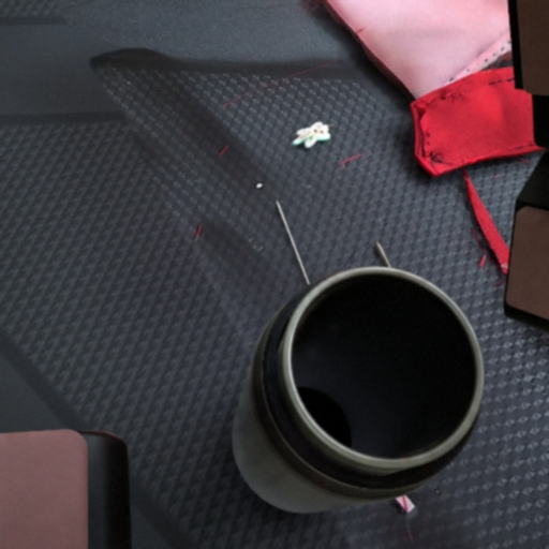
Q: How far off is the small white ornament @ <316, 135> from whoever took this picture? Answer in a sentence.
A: The image puts the small white ornament @ <316, 135> at a depth of 262 millimeters.
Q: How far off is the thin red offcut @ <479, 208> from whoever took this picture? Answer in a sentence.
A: The image puts the thin red offcut @ <479, 208> at a depth of 253 millimeters.
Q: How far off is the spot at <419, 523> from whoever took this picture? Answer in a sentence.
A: The image puts the spot at <419, 523> at a depth of 202 millimeters.
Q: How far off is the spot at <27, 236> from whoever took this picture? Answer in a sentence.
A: The image puts the spot at <27, 236> at a depth of 239 millimeters.
